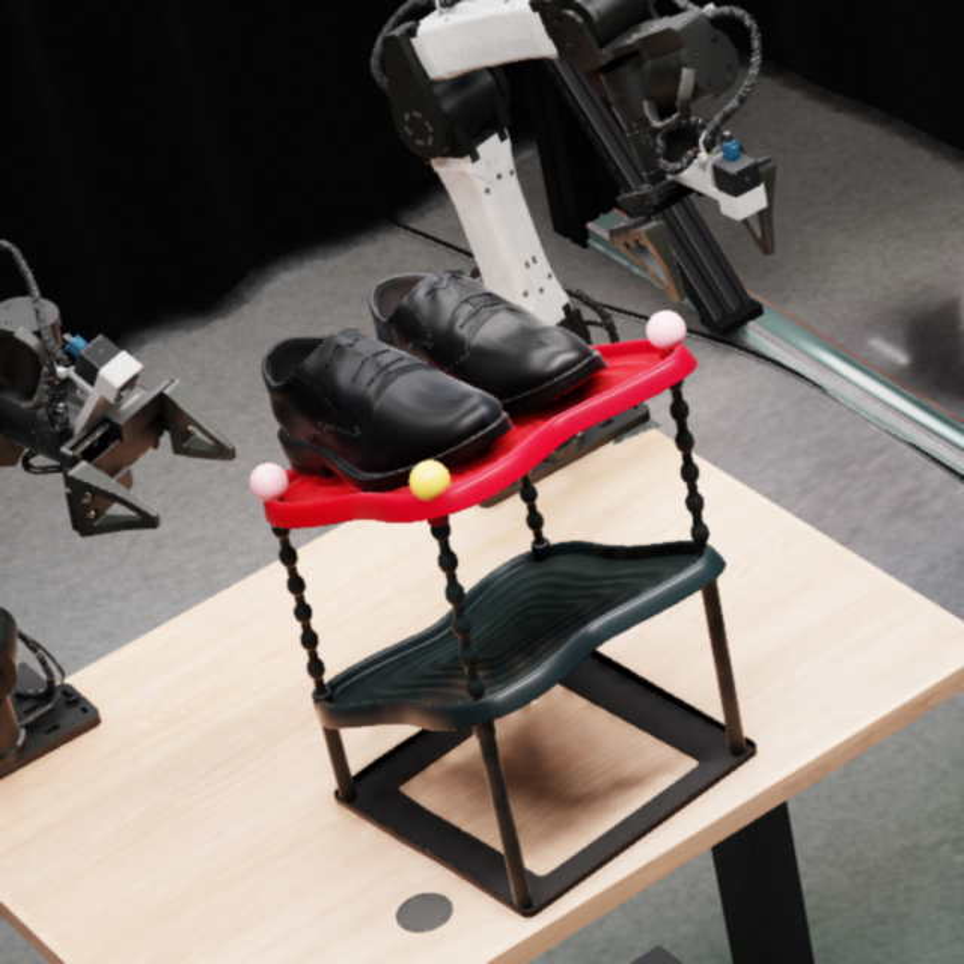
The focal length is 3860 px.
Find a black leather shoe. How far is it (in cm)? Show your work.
Position in the image: (377, 416)
Opposite edges: (345, 480), (407, 354)
Size in the image = sqrt((407 - 345)^2 + (480 - 354)^2) = 140 px
Real size: about 11.0 cm
Distance = focal length * real size / size in the image = 3860 * 11.0 / 140 = 303.3 cm
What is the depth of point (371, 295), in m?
3.178
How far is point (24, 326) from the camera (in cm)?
317.3
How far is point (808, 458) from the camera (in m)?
4.790
